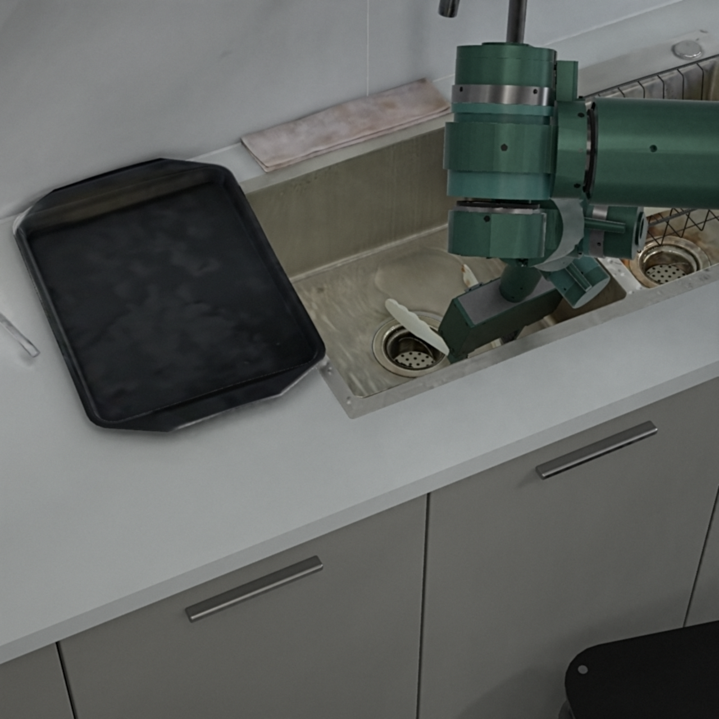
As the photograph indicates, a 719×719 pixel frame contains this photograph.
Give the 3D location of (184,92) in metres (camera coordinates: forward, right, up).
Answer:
(2.093, -0.218, 0.333)

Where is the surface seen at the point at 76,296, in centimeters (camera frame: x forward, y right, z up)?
(200.4, -33.8, 7.6)

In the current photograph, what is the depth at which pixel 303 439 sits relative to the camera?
1857 millimetres

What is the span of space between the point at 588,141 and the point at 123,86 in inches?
36.75

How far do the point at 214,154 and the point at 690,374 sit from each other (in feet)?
2.244

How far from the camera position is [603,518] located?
6.915ft

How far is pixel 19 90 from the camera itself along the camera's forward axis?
197.3 cm

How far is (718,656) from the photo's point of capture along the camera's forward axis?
2.214 metres

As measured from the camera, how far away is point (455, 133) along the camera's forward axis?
1249 mm

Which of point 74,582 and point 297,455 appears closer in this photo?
point 74,582

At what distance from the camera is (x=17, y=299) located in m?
2.004

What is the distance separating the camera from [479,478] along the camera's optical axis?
1911mm

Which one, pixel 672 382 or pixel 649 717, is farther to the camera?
pixel 649 717

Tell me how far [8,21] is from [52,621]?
686 mm

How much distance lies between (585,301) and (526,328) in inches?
13.10

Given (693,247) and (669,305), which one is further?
(693,247)

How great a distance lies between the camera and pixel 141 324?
1972 millimetres
